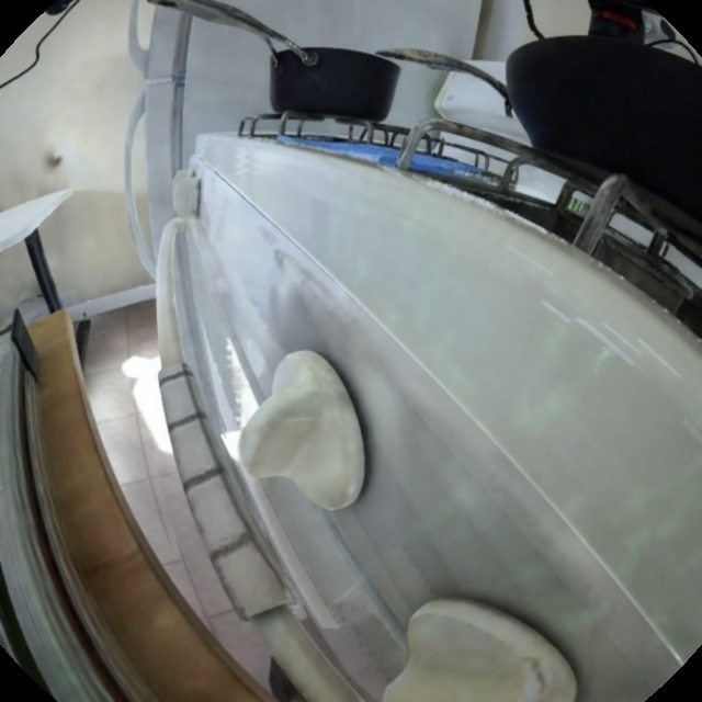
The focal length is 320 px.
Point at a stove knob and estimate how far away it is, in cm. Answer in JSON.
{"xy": [304, 452], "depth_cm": 8.8}
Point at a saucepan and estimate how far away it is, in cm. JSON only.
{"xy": [353, 76], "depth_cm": 24.8}
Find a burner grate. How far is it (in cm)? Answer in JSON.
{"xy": [440, 150], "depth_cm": 34.8}
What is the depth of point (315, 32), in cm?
37.7
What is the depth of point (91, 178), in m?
0.982
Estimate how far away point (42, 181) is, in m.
0.812
